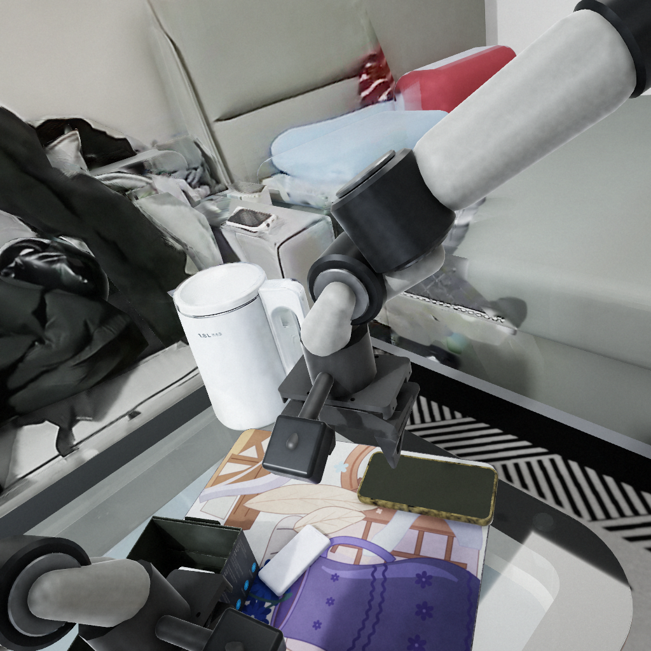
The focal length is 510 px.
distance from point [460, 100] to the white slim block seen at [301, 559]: 192 centimetres.
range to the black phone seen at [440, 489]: 61 centimetres.
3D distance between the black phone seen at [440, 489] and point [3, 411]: 89 centimetres.
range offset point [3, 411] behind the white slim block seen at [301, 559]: 45 centimetres.
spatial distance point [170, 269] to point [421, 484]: 71 centimetres.
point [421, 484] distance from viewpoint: 62 centimetres.
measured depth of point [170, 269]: 108 centimetres.
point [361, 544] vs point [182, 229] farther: Point [182, 229].
